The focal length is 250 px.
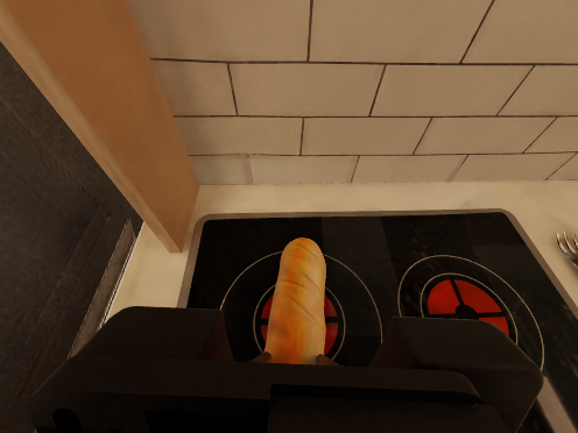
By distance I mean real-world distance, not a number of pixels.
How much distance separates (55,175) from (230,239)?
260mm

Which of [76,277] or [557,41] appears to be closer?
[557,41]

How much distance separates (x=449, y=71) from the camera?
0.165 metres

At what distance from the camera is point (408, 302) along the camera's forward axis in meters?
0.176

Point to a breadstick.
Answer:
[304,312]

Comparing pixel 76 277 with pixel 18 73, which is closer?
pixel 18 73

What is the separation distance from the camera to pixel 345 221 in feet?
0.710

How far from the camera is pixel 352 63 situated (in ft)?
0.524

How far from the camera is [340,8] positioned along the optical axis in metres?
0.137

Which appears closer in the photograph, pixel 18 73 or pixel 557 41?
pixel 557 41

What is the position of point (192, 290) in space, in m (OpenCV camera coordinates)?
(-0.068, 0.053, 0.180)

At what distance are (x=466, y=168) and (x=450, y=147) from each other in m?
0.038

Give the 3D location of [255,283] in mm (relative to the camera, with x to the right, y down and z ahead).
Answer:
(-24, 49, 184)

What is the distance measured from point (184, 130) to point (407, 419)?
0.212 meters

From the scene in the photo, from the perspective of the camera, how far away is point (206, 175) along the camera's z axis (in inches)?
9.27

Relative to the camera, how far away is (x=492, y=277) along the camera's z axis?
187 mm

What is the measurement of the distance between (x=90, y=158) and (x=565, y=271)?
1.753 ft

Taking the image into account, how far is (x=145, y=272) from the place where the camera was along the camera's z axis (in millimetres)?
192
